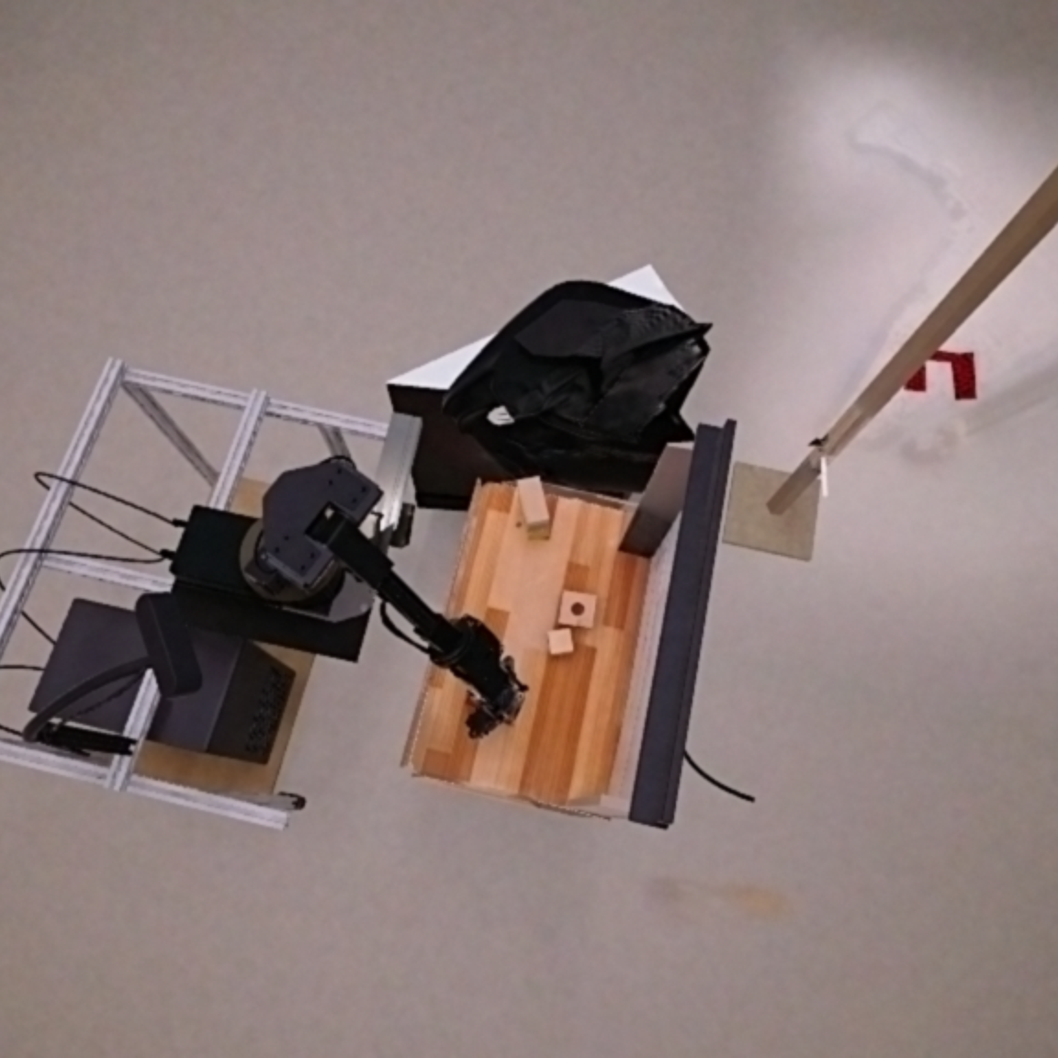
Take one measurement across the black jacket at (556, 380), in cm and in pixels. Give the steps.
Real size ≈ 31.8 cm
Opposite edges: (468, 364), (682, 403)
Size in pixels = sqrt((682 - 468)^2 + (403 - 364)^2) = 218 px
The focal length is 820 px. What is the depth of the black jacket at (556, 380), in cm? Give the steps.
Distance from the camera = focal length * real size / size in pixels = 820 * 31.8 / 218 = 119.6 cm
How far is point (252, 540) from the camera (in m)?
0.947
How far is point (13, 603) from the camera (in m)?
1.033
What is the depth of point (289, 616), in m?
1.023
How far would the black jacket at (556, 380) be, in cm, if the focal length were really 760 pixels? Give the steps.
Distance from the camera = focal length * real size / size in pixels = 760 * 31.8 / 218 = 110.9 cm
